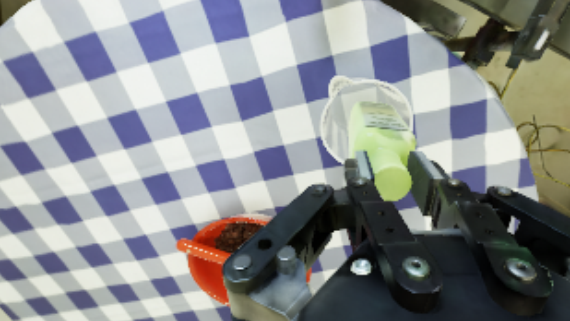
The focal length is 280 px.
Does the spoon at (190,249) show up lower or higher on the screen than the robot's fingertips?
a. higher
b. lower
b
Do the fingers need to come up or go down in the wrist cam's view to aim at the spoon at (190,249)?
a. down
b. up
a
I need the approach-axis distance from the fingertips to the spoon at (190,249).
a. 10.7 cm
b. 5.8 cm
a
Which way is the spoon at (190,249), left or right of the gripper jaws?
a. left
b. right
a
